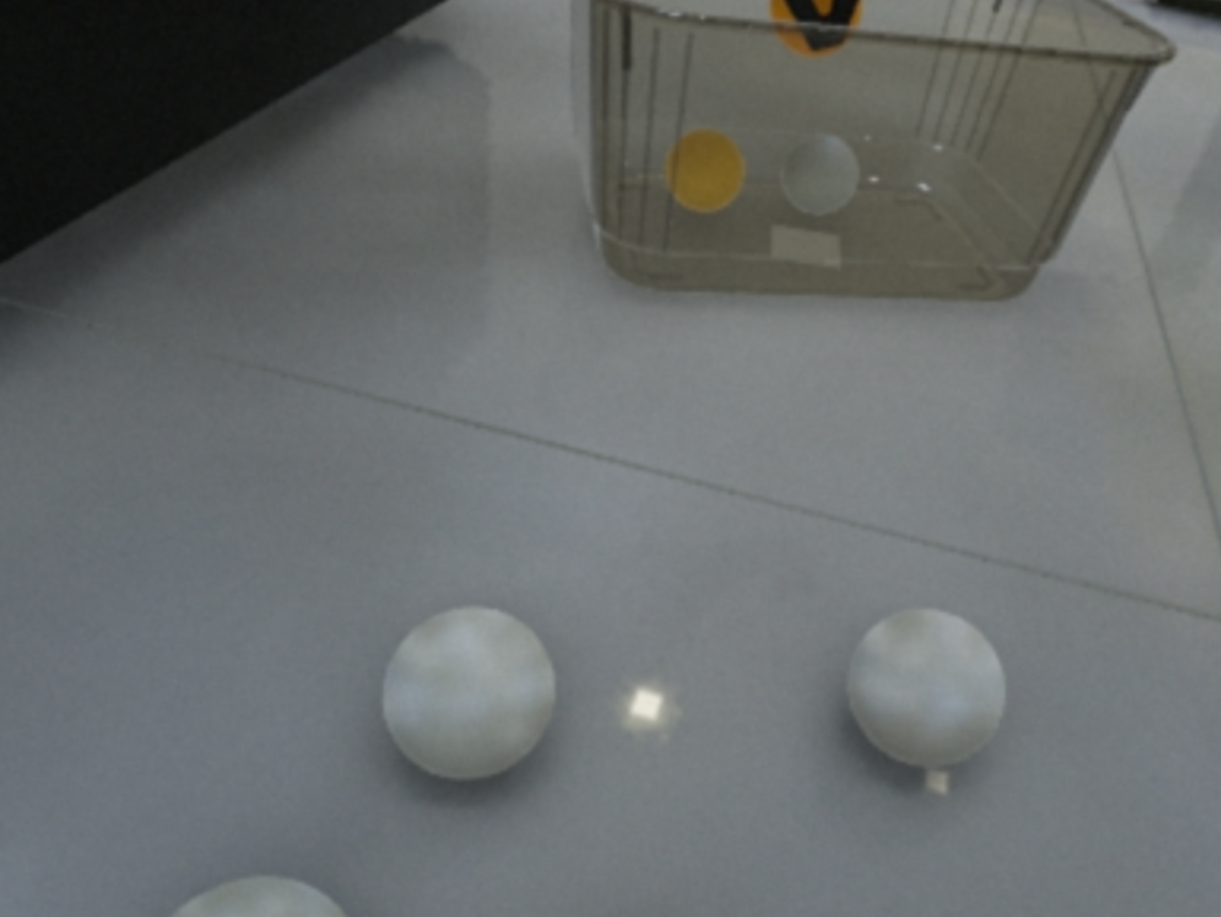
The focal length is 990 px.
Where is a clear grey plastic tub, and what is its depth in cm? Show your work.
Pixel: (911, 166)
Endpoints: (571, 90), (1109, 150)
Apparent size = √((1109 − 571)² + (150 − 90)²) = 541 px
True size ≈ 23.0 cm
Depth = focal length × true size ÷ apparent size = 990 × 23.0 ÷ 541 = 42.1 cm
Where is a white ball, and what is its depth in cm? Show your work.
Pixel: (911, 705)
Endpoints: (870, 631), (982, 743)
Apparent size = √((982 − 870)² + (743 − 631)²) = 158 px
True size ≈ 3.9 cm
Depth = focal length × true size ÷ apparent size = 990 × 3.9 ÷ 158 = 24.4 cm
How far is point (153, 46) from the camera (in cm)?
37.6
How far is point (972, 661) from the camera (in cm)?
24.6
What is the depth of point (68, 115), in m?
0.342
